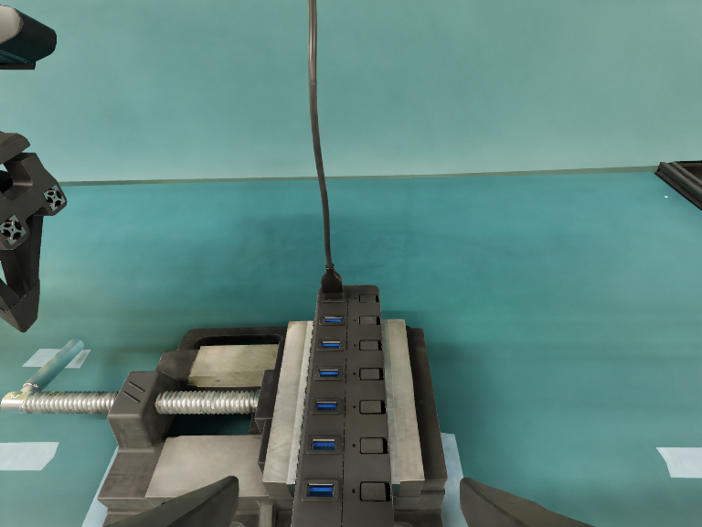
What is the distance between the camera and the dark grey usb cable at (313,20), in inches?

6.3 inches

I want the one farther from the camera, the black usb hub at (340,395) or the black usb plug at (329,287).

the black usb plug

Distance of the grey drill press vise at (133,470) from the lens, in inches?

8.4 inches

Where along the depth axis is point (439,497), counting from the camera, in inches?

7.6 inches

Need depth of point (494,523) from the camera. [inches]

4.1 inches

